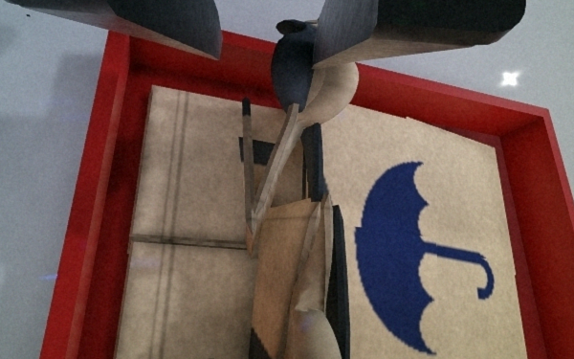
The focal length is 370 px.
The camera depth at the point at (213, 115) is 0.203 meters.
From where the picture was taken, the point at (495, 346) is about 0.214 meters away.
The camera sees the point at (156, 210) at a depth of 0.177 meters.
Between the point at (555, 80) and the point at (473, 10), the one closer to the camera is the point at (473, 10).
